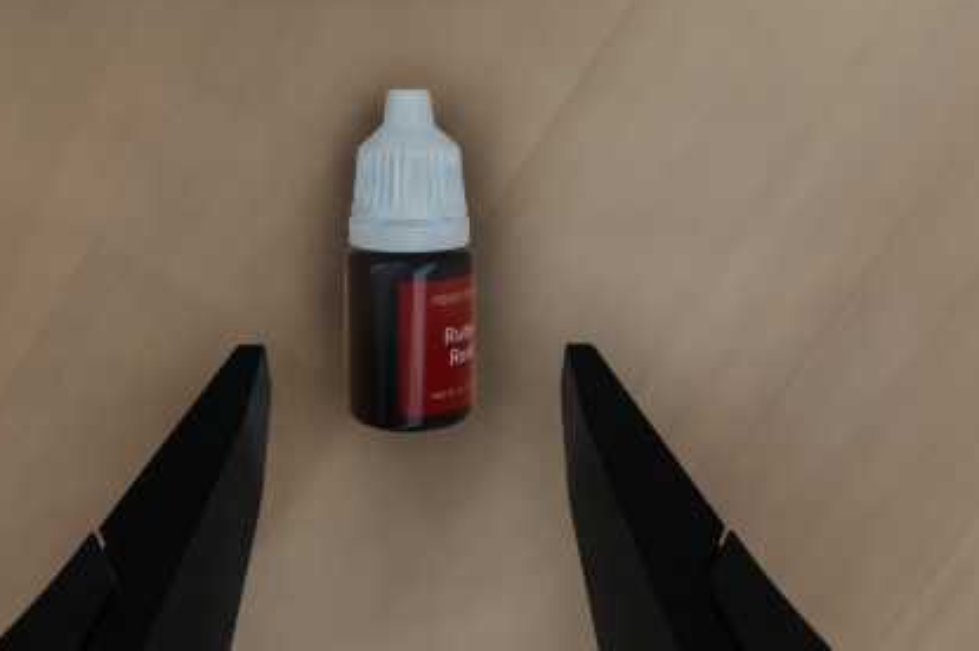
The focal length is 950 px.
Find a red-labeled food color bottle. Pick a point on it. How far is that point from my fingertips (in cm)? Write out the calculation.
Where the fingertips would meet: pixel (416, 368), depth: about 13.1 cm
Red-labeled food color bottle: pixel (432, 362), depth: about 13.0 cm
Ahead = object depth - fingertip depth = 13.0 - 13.1 = -0.1 cm
Right of the fingertips: about 0.2 cm
Down from the fingertips: about -0.1 cm
Total distance = sqrt(ahead^2 + right^2 + down^2) = sqrt((-0.1)^2 + 0.2^2 + (-0.1)^2) = 0.2 cm
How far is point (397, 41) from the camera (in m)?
0.14
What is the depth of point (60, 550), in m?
0.15
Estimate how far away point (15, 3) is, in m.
0.14
